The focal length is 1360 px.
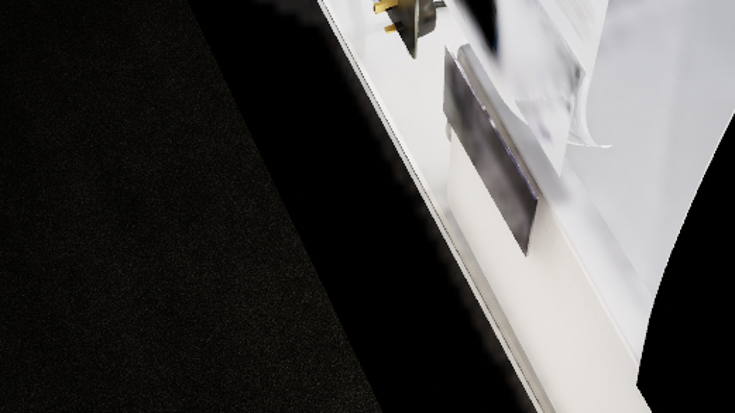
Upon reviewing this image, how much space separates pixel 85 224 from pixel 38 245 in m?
0.082

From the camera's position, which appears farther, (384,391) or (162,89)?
(162,89)

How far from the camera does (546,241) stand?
3.164 ft

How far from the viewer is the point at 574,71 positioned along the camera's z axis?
778 millimetres

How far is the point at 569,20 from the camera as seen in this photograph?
758mm

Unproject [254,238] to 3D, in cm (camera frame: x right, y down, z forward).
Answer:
(-18.5, 5.3, 222.5)

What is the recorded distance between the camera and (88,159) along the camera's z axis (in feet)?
7.564

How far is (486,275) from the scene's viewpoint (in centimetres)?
115.8

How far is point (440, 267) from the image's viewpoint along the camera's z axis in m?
1.272

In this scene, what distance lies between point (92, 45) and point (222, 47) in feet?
1.309

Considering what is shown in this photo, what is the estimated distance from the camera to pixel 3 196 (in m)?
2.272

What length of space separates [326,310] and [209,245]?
22.6 centimetres

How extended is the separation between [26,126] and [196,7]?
1.225 feet

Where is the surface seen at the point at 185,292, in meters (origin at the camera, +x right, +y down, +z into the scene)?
(-0.291, 0.138, 2.179)

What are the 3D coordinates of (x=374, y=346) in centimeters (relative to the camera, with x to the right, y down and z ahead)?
(0.9, 18.6, 180.1)

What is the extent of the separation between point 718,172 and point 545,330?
419 millimetres

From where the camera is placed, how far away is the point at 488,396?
1282 mm

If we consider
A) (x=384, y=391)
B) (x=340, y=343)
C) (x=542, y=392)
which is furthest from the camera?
(x=340, y=343)

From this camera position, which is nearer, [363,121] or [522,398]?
[522,398]

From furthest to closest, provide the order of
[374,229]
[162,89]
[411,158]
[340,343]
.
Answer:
[162,89], [340,343], [374,229], [411,158]

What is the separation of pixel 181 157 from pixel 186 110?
95 mm

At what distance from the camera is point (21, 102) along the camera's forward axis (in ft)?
7.763

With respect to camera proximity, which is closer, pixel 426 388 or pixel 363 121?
pixel 363 121
